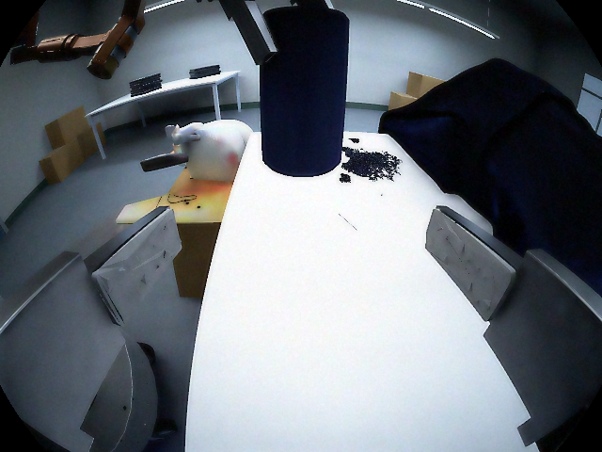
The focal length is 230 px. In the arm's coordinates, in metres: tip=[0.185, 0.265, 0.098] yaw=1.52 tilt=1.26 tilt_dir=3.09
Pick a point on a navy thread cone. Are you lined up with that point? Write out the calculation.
Navy thread cone: at (298, 70)
Where the gripper would land if lowered straight down: (300, 368)
Gap right in the image ≈ -0.002 m
Gap up in the image ≈ 0.086 m
Image right, in the arm's axes = (cos(yaw), sin(yaw)) = (cos(1.52), sin(1.52)) = (0.051, 0.999)
Image up, in the arm's axes = (-sin(yaw), cos(yaw)) = (-0.999, 0.051)
Move = gap right * image right + gap up * image up = -0.002 * (0.051, 0.999) + 0.086 * (-0.999, 0.051) = (-0.086, 0.002) m
Goal = tip + move = (0.185, 0.265) + (-0.086, 0.002) = (0.099, 0.267) m
Length of the move = sqrt((-0.086)^2 + 0.002^2) = 0.086 m
Lined up (within 0.02 m)? 0.086 >= 0.02, so no
